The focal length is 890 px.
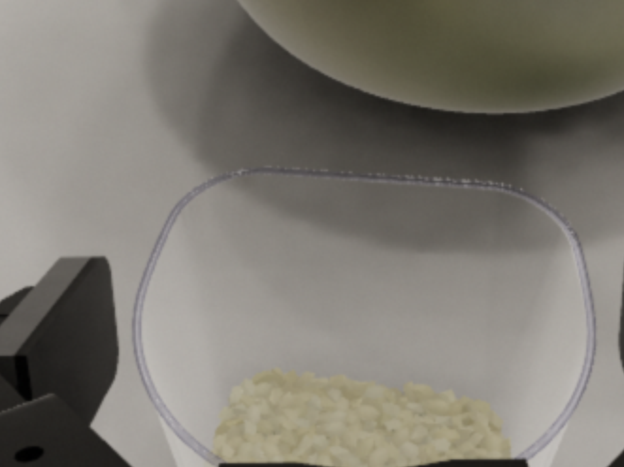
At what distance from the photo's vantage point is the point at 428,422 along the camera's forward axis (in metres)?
0.184

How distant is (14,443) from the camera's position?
0.084 m

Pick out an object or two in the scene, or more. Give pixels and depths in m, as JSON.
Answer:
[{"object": "clear plastic container", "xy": [253, 264], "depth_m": 0.172}]

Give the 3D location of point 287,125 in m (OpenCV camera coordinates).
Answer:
(-0.008, -0.035, 0.286)

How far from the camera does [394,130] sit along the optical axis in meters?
0.282

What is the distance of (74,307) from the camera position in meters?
0.132

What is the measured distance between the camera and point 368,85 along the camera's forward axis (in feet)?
0.850

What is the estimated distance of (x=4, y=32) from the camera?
0.325 metres

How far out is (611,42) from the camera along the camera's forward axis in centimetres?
22.3

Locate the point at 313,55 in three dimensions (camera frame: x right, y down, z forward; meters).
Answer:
(0.001, -0.052, 0.259)

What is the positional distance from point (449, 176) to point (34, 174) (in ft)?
0.410

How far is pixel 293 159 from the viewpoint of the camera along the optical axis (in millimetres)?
275
